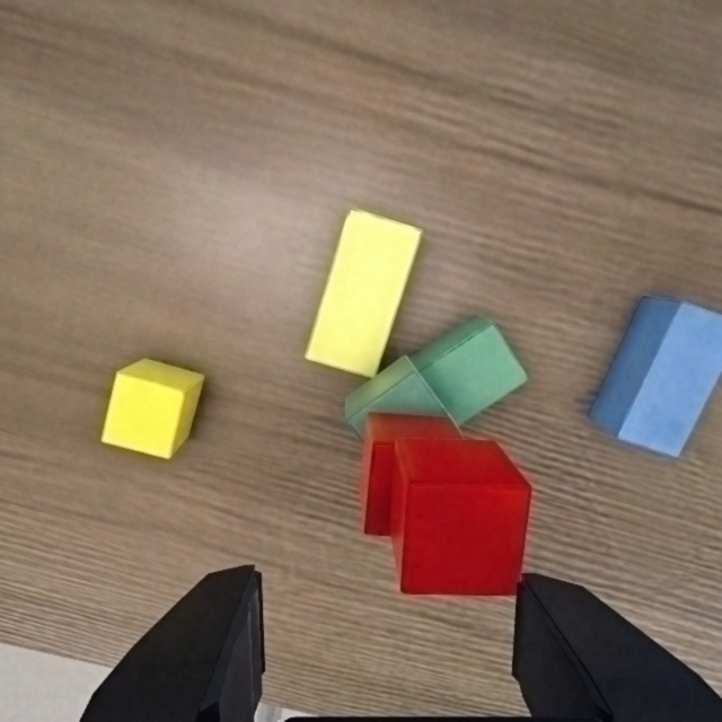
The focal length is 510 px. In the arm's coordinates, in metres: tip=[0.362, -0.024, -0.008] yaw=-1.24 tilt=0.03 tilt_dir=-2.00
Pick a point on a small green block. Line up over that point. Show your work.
Small green block: pixel (401, 394)
Spot straight below the gripper: (378, 510)
Gap right in the image ≈ 0.009 m
Gap up in the image ≈ 0.027 m
Image right, in the arm's axes = (cos(yaw), sin(yaw)) = (cos(-1.24), sin(-1.24)) = (0.325, -0.946)
Image up, in the arm's axes = (-sin(yaw), cos(yaw)) = (0.946, 0.325)
Move = gap right · image right + gap up · image up = 0.009 · (0.325, -0.946) + 0.027 · (0.946, 0.325) = (0.028, 0.000) m
Target = tip + move = (0.362, -0.024) + (0.028, 0.000) = (0.390, -0.024) m
Length of the move = √(0.028² + 0.000²) = 0.028 m
Lined up already (within 0.02 m)? 0.028 ≥ 0.02, so no
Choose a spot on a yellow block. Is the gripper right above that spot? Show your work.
Yellow block: pixel (138, 416)
Spot straight below the gripper: (378, 510)
Gap right in the image ≈ -0.093 m
Gap up in the image ≈ 0.011 m
Image right, in the arm's axes = (cos(yaw), sin(yaw)) = (cos(-1.24), sin(-1.24)) = (0.325, -0.946)
Image up, in the arm's axes = (-sin(yaw), cos(yaw)) = (0.946, 0.325)
Move = gap right · image right + gap up · image up = -0.093 · (0.325, -0.946) + 0.011 · (0.946, 0.325) = (-0.020, 0.092) m
Target = tip + move = (0.362, -0.024) + (-0.020, 0.092) = (0.342, 0.068) m
Length of the move = √((-0.020)² + 0.092²) = 0.094 m
Lined up (within 0.02 m)? 0.094 ≥ 0.02, so no
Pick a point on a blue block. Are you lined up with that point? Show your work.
Blue block: pixel (676, 354)
Spot straight below the gripper: (378, 510)
Gap right in the image ≈ 0.121 m
Gap up in the image ≈ 0.035 m
Image right, in the arm's axes = (cos(yaw), sin(yaw)) = (cos(-1.24), sin(-1.24)) = (0.325, -0.946)
Image up, in the arm's axes = (-sin(yaw), cos(yaw)) = (0.946, 0.325)
Move = gap right · image right + gap up · image up = 0.121 · (0.325, -0.946) + 0.035 · (0.946, 0.325) = (0.072, -0.103) m
Target = tip + move = (0.362, -0.024) + (0.072, -0.103) = (0.434, -0.127) m
Length of the move = √(0.072² + (-0.103)²) = 0.126 m
Lined up (within 0.02 m)? 0.126 ≥ 0.02, so no
